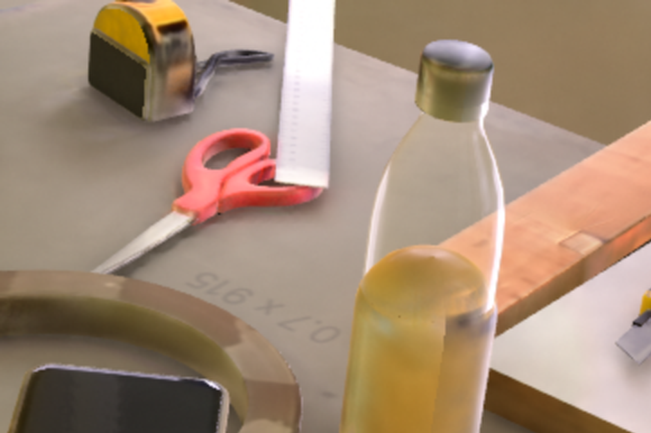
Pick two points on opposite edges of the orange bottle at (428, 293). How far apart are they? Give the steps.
Real span: about 5.9 cm
Edges: (358, 285), (497, 302)
Span in the image = sqrt((497 - 358)^2 + (302 - 285)^2) = 140 px
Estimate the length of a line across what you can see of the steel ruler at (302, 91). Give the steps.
Real span: about 2.9 cm
Edges: (281, 90), (331, 94)
Span in the image = sqrt((331 - 281)^2 + (94 - 90)^2) = 50 px
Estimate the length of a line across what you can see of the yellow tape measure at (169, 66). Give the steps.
Real span: about 5.7 cm
Edges: (141, 120), (190, 27)
Span in the image = sqrt((190 - 141)^2 + (120 - 27)^2) = 105 px
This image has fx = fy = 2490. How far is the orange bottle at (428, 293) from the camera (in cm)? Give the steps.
Distance = focal length * real span / span in the image = 2490 * 5.9 / 140 = 104.9 cm
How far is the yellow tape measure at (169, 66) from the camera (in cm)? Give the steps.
Distance = focal length * real span / span in the image = 2490 * 5.7 / 105 = 135.2 cm
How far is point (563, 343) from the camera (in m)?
1.159
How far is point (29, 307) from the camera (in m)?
1.142
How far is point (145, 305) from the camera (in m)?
1.143
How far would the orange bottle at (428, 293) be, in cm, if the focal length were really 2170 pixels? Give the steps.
Distance = focal length * real span / span in the image = 2170 * 5.9 / 140 = 91.5 cm
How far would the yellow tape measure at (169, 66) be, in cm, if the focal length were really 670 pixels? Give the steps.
Distance = focal length * real span / span in the image = 670 * 5.7 / 105 = 36.4 cm
